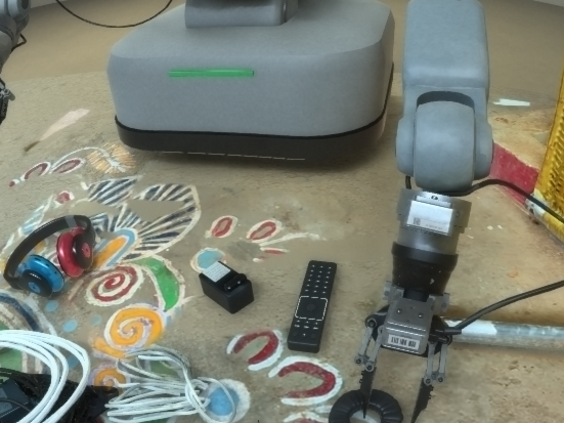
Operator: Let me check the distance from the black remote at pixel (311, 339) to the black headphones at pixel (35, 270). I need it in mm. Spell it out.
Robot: four hundred thirty-six millimetres
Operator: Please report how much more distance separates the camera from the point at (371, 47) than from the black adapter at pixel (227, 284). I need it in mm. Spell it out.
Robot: one hundred sixty-five millimetres
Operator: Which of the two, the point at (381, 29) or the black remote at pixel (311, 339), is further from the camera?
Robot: the point at (381, 29)
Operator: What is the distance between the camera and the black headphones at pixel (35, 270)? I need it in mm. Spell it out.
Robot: six hundred sixty-three millimetres
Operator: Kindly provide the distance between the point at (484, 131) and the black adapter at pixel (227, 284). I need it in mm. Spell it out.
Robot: three hundred eighty-three millimetres
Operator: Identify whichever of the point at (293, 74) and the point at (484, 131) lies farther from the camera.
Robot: the point at (293, 74)
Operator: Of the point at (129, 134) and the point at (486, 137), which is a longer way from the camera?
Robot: the point at (129, 134)
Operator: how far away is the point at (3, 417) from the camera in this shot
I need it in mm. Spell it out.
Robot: four hundred fifty-nine millimetres
